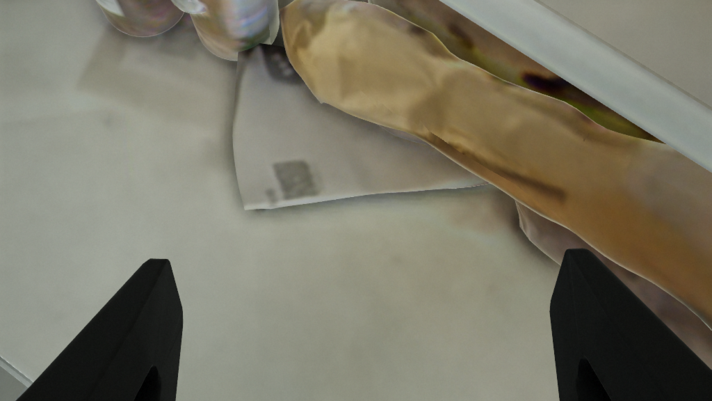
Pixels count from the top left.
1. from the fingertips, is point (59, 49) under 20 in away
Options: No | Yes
Yes
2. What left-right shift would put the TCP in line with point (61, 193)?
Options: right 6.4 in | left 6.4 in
left 6.4 in
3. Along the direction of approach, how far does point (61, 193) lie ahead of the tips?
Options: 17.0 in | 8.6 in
8.6 in
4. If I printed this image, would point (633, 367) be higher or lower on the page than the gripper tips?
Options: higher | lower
lower
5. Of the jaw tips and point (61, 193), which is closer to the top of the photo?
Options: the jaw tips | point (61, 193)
point (61, 193)
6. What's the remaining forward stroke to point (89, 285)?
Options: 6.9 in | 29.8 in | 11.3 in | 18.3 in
6.9 in
